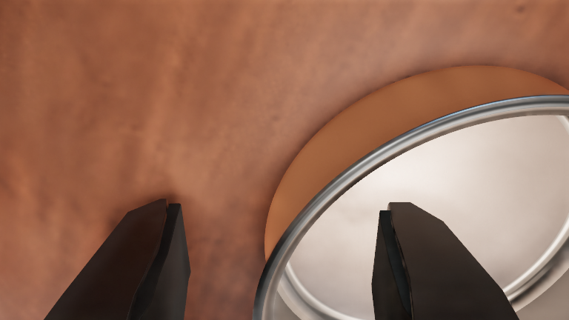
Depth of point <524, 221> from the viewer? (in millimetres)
Approx. 144 millimetres.
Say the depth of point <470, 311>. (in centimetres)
Approx. 9 centimetres.
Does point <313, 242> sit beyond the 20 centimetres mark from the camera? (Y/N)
N.
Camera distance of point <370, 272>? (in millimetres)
Approx. 146 millimetres.
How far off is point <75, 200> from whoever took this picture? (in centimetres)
Approx. 12 centimetres.
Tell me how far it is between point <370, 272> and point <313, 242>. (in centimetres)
Approx. 2 centimetres.
